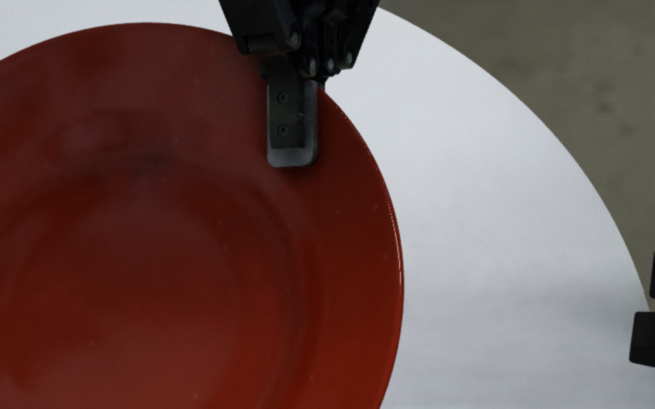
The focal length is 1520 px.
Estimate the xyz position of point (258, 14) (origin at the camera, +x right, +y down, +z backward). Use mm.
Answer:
(-28, -77, -620)

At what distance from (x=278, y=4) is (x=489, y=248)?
413mm

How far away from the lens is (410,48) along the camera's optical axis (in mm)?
1146

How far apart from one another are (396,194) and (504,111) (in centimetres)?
11.3

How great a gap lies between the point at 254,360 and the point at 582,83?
5.432 feet

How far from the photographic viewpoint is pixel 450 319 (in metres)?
0.953

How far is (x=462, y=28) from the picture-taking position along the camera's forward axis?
2.343 m

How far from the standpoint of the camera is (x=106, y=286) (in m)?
0.670

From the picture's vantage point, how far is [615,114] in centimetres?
217.4

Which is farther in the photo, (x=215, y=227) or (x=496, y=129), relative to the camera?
(x=496, y=129)

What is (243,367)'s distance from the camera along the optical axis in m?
0.640

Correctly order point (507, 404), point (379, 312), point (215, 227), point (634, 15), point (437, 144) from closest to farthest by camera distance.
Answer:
point (379, 312)
point (215, 227)
point (507, 404)
point (437, 144)
point (634, 15)

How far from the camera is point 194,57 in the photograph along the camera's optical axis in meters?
0.672

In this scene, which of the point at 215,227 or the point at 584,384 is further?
the point at 584,384

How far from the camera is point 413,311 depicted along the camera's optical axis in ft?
3.150

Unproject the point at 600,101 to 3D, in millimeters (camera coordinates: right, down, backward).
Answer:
(394, -148, -2196)

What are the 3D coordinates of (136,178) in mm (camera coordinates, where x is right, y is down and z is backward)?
(-86, -12, -685)

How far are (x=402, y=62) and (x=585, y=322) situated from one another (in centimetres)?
28.2

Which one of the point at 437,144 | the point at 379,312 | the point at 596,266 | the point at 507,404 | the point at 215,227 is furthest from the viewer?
the point at 437,144

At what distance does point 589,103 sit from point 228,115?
5.214 ft

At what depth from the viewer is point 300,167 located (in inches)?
25.40

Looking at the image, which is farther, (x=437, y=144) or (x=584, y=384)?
(x=437, y=144)

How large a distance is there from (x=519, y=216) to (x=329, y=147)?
395mm
